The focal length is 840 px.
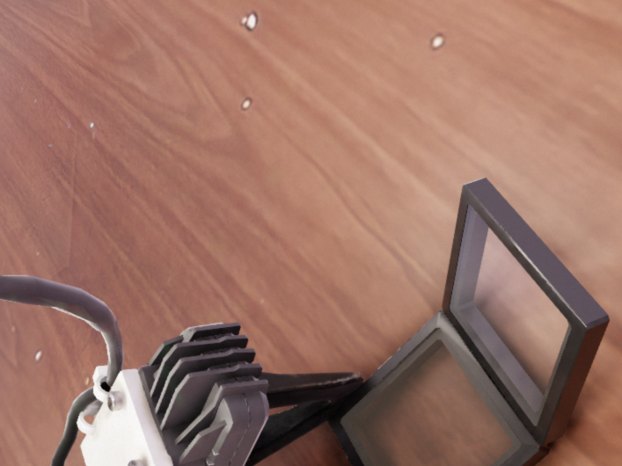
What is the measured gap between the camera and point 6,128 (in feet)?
2.080

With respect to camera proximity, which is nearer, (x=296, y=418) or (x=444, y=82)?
(x=296, y=418)

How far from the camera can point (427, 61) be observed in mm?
389

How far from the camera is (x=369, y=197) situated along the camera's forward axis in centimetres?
38.6

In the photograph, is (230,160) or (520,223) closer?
(520,223)

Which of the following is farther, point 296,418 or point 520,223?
point 296,418

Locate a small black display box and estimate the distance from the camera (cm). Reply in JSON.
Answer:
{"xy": [519, 398], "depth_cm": 29.3}

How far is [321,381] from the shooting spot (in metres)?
0.333

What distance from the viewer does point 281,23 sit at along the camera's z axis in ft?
1.530

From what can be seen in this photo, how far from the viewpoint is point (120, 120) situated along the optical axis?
54.0 centimetres

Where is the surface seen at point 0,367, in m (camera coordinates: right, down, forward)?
(-0.195, 0.085, 0.538)

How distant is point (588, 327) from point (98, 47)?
44.2cm

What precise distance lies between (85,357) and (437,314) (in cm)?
23.9

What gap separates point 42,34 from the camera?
25.39 inches

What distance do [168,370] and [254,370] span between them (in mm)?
23

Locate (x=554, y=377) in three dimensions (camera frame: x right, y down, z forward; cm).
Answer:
(7.8, 4.6, 26.5)

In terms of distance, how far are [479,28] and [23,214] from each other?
1.148 ft

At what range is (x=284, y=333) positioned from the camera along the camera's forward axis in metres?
0.394
